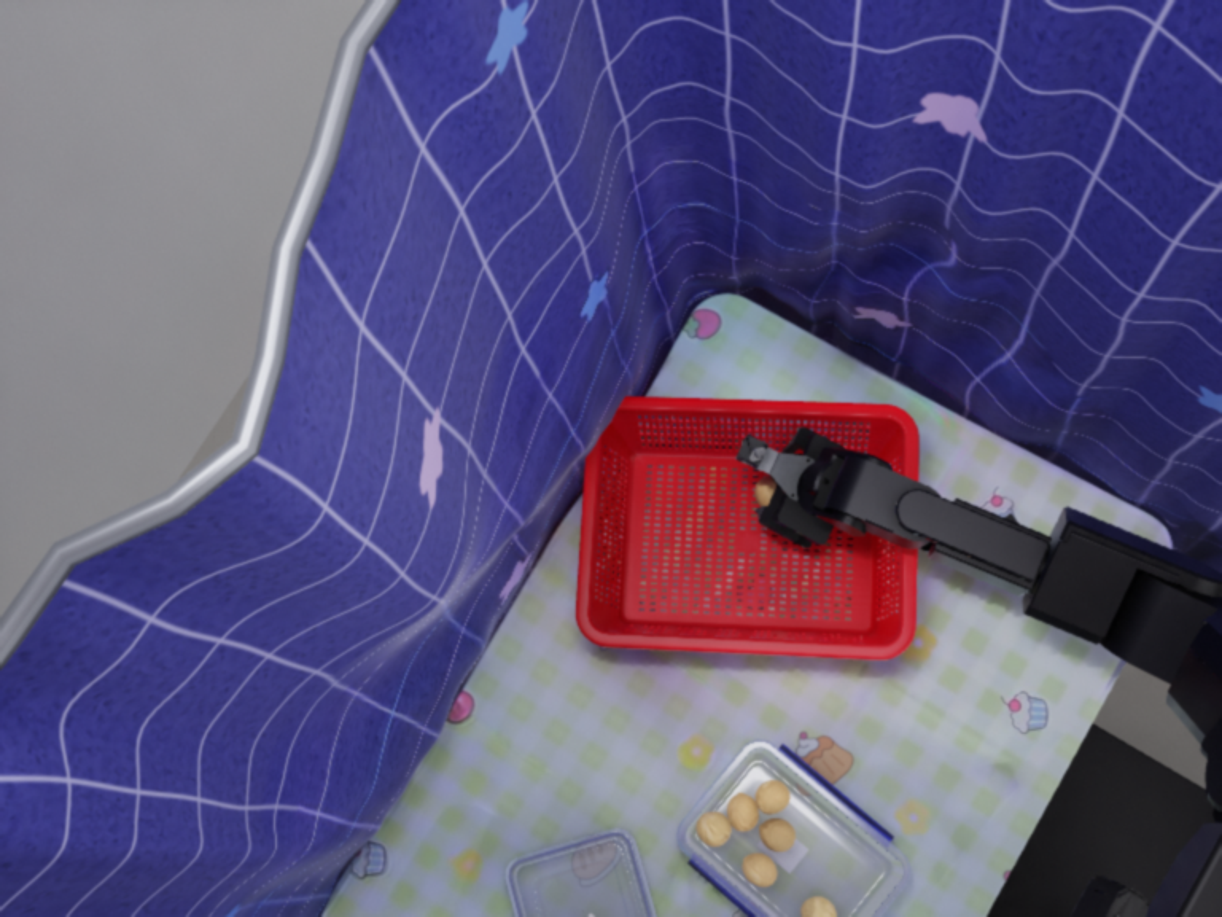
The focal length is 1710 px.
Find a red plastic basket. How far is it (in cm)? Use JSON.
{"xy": [895, 639], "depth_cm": 174.6}
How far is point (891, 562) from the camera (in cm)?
180.1
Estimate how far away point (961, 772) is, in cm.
181.2
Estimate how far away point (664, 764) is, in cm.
184.4
